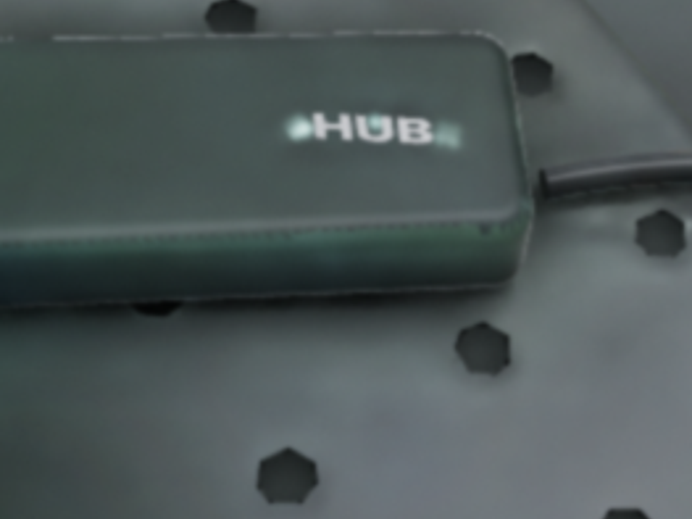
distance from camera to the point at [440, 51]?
approximately 6.0 inches
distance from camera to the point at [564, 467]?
approximately 5.8 inches
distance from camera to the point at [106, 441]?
approximately 5.8 inches
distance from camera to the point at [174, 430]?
approximately 5.8 inches
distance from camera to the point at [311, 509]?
approximately 5.7 inches
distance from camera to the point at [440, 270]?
approximately 5.9 inches
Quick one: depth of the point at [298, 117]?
approximately 5.9 inches
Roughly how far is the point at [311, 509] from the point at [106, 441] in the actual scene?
approximately 0.9 inches
